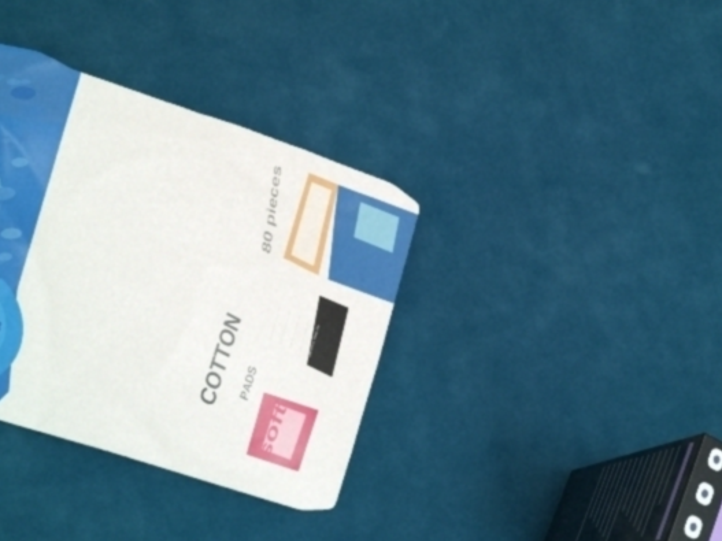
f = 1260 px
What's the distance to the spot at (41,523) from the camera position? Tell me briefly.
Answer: About 42.1 cm.
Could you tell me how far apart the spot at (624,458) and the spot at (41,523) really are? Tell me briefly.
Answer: Estimated: 19.9 cm.
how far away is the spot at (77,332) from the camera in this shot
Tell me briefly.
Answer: Close to 43.3 cm.
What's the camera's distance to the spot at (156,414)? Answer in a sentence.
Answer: The camera is 43.5 cm from the spot at (156,414).
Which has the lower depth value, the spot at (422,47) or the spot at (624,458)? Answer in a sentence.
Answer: The spot at (624,458) sits closer.
